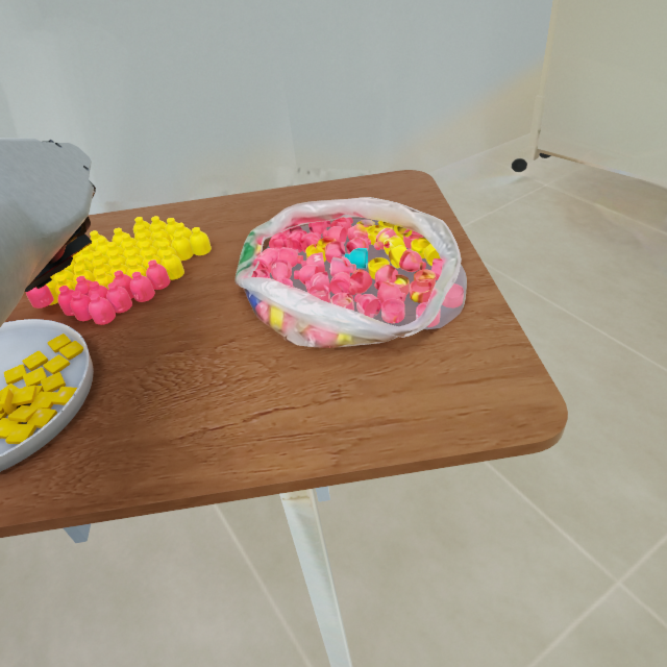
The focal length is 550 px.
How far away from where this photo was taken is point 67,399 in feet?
1.991

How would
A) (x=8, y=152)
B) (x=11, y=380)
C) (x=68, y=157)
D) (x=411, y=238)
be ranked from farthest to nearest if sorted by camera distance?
(x=411, y=238) > (x=11, y=380) > (x=68, y=157) > (x=8, y=152)

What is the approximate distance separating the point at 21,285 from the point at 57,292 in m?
0.410

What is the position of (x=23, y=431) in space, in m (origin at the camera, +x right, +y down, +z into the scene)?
(-0.324, 0.103, 0.578)

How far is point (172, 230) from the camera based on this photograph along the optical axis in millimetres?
836

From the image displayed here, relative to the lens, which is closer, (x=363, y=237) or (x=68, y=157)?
(x=68, y=157)

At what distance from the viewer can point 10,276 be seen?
1.158ft

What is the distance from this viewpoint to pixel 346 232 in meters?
0.811

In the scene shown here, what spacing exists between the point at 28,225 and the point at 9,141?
0.104m

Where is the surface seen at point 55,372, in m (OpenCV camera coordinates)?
(-0.323, 0.046, 0.645)

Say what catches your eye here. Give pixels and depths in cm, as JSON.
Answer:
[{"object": "white plate", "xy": [22, 339], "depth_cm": 70.1}, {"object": "small pink bottle", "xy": [119, 301], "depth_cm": 72.7}, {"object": "clear plastic bag", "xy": [289, 309], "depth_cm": 66.3}]

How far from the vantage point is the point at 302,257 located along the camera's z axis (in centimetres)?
77.1

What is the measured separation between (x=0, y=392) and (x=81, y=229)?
0.687 ft

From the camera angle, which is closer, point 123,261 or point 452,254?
point 452,254

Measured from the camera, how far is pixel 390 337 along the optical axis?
2.039 ft

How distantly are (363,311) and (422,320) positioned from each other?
7.8 cm

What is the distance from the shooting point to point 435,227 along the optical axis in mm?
737

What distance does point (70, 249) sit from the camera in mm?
665
